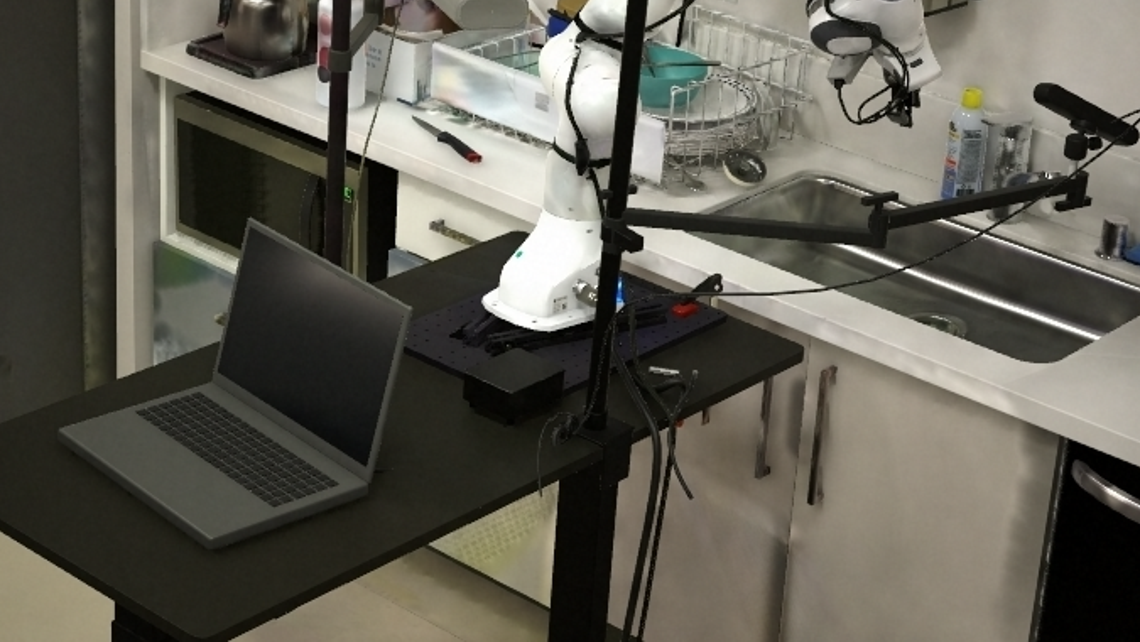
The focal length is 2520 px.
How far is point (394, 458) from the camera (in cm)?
338.8
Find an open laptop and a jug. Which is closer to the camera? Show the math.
Open laptop: pixel (267, 426), depth ≈ 340.8 cm
Jug: pixel (266, 22), depth ≈ 477.3 cm
Compare the depths: 340.8 < 477.3
Closer: open laptop
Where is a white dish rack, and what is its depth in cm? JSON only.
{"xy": [509, 95], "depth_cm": 449.0}
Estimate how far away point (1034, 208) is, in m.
4.328
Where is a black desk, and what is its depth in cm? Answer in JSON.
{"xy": [428, 478], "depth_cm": 334.1}
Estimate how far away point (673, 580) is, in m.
4.310
